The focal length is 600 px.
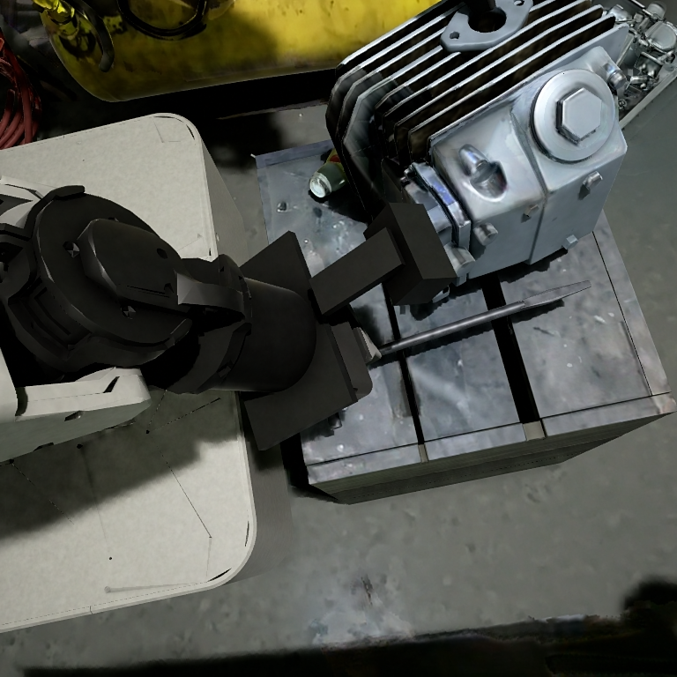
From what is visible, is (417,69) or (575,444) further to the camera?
(575,444)

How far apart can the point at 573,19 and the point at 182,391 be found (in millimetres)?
315

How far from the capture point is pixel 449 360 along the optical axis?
0.455m

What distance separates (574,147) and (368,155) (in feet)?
0.453

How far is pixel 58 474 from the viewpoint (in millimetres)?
551

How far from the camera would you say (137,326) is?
0.676 feet

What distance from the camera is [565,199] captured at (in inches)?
14.38

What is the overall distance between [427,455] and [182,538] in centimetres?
23.6

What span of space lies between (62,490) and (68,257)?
420 mm

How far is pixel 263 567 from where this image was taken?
606 mm

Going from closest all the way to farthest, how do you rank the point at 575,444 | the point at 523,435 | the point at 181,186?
the point at 523,435, the point at 575,444, the point at 181,186

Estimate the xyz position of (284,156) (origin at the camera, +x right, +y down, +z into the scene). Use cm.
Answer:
(-4.8, -16.0, 52.7)

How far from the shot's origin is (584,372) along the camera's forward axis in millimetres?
443

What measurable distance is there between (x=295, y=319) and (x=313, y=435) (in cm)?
17.1

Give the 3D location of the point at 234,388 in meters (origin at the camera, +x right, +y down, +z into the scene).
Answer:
(-0.050, 0.024, 0.289)

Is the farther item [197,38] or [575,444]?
[197,38]

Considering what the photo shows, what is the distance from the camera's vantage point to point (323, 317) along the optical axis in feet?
1.028

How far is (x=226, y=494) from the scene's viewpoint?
1.742 feet

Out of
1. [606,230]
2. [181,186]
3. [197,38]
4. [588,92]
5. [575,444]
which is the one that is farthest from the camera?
[197,38]

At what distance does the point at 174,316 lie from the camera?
224 millimetres

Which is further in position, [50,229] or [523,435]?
[523,435]

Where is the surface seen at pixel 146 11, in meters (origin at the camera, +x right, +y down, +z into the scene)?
(-0.229, -0.390, 0.718)

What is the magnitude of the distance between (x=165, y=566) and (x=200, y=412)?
0.135 m
